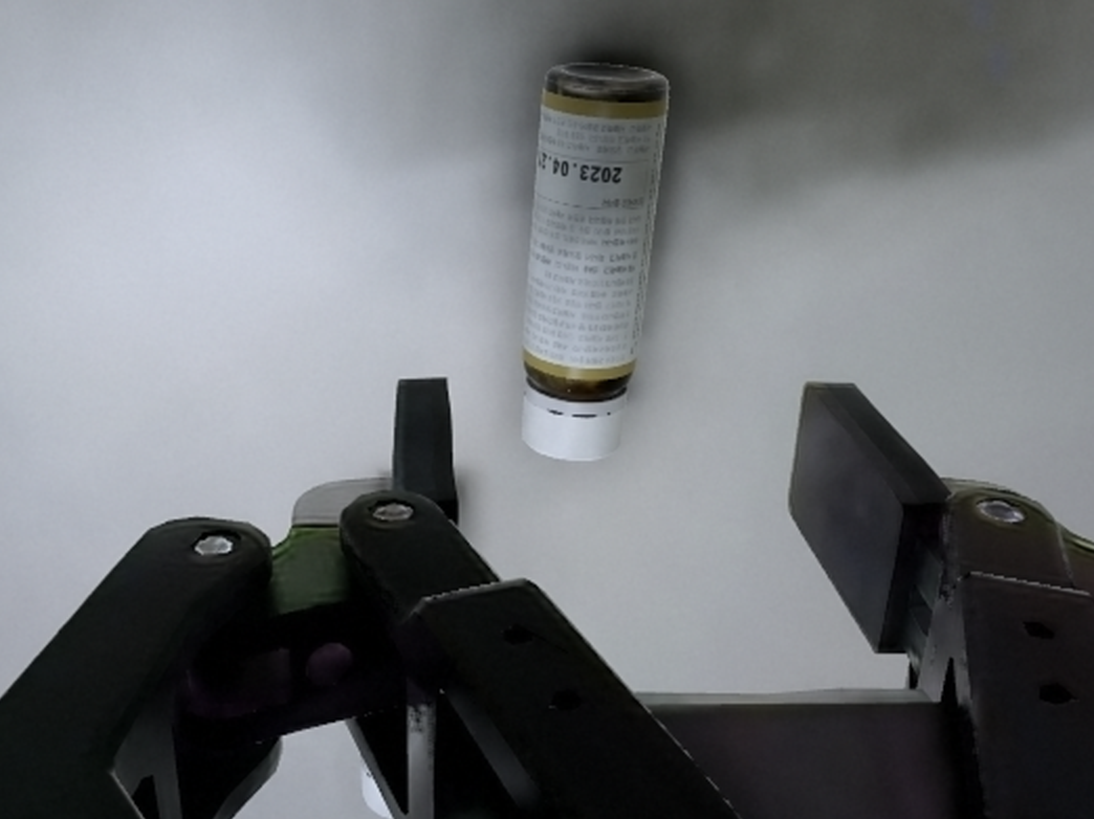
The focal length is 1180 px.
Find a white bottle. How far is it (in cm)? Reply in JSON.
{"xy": [598, 239], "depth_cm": 22.4}
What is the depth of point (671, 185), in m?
0.245
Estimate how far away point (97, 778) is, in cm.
8.8
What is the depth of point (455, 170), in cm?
24.2
